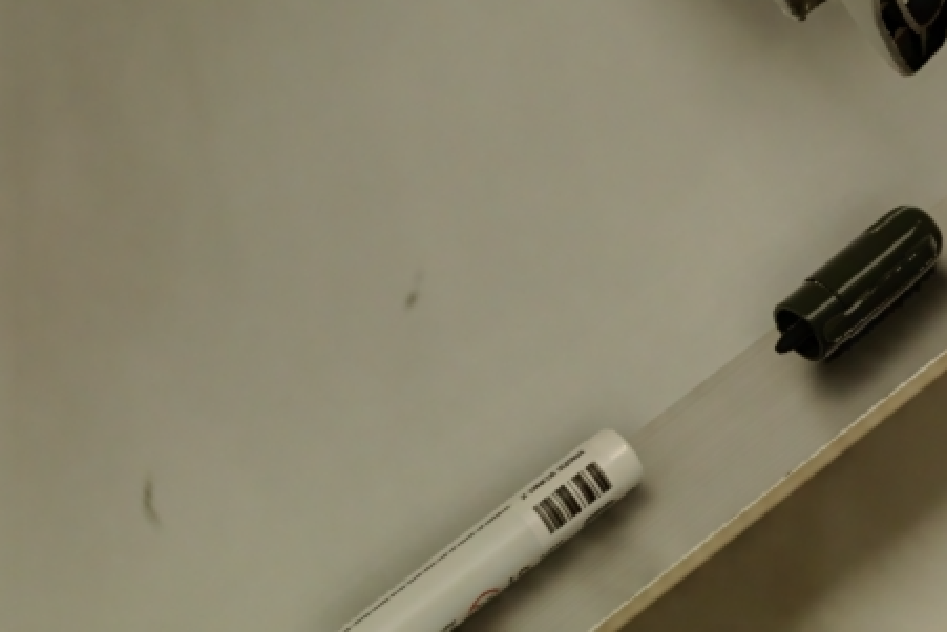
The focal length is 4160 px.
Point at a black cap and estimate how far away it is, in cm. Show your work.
Location: (819, 297)
Edges: (777, 351), (932, 218)
Apparent size = sqrt((932 - 777)**2 + (351 - 218)**2) = 204 px
Physical size ~ 4.7 cm
Distance from the camera = focal length * physical size / apparent size = 4160 * 4.7 / 204 = 95.8 cm
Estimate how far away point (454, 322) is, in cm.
88.1
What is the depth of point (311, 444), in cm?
86.7
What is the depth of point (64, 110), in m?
0.829
